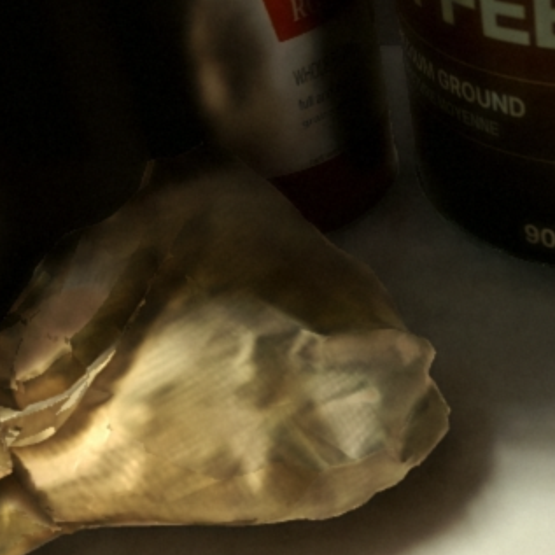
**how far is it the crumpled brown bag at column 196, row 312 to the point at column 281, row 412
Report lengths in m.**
~0.037m.

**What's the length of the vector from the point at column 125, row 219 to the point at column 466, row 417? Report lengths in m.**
~0.114m.

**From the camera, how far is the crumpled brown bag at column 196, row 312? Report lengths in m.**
~0.393m.

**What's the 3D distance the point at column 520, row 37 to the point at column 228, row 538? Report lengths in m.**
~0.164m.

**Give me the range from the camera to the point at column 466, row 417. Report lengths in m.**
~0.431m.

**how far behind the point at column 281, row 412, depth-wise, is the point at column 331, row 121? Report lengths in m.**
~0.109m.

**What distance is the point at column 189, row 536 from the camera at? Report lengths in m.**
~0.413m.

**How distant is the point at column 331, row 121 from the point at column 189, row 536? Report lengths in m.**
~0.150m.

